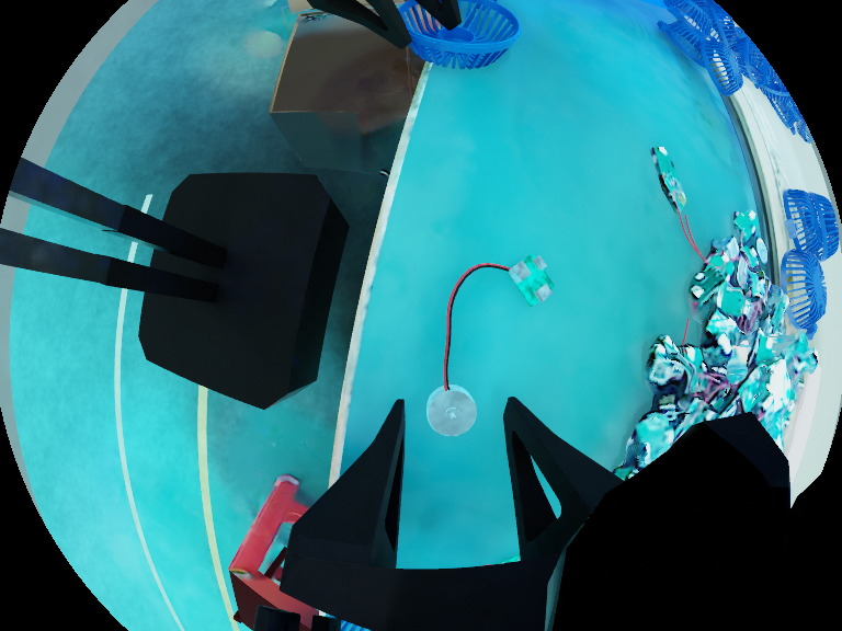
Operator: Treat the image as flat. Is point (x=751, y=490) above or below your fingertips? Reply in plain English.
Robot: Point (x=751, y=490) appears below the fingertips in the image.
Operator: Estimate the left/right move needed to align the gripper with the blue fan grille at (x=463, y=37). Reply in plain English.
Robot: Measured left/right from the fingertips, the blue fan grille at (x=463, y=37) sits 1.7 cm to the right.
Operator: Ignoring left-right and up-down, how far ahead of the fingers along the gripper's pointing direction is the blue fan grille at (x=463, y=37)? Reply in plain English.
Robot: Projected onto the approach axis, the distance from the fingertips to the blue fan grille at (x=463, y=37) comes to 15.9 cm.
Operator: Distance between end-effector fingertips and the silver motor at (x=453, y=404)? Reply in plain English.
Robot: The separation between the fingertips and the silver motor at (x=453, y=404) measures 0.9 cm.
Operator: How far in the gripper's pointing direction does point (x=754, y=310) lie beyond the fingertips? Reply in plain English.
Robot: The axial distance from the jaws to point (x=754, y=310) is 1.7 cm.
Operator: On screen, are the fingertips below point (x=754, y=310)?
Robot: Yes.
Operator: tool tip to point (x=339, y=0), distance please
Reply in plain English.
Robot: Straight-line range from the fingertips to point (x=339, y=0): 24.5 cm.
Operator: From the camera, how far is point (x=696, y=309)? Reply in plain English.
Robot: Point (x=696, y=309) has a depth from the camera of 13.7 cm.
